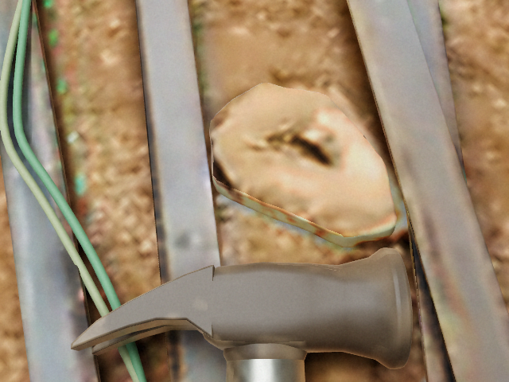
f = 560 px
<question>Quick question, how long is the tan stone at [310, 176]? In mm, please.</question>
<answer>61</answer>
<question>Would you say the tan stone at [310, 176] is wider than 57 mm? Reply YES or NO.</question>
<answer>NO</answer>
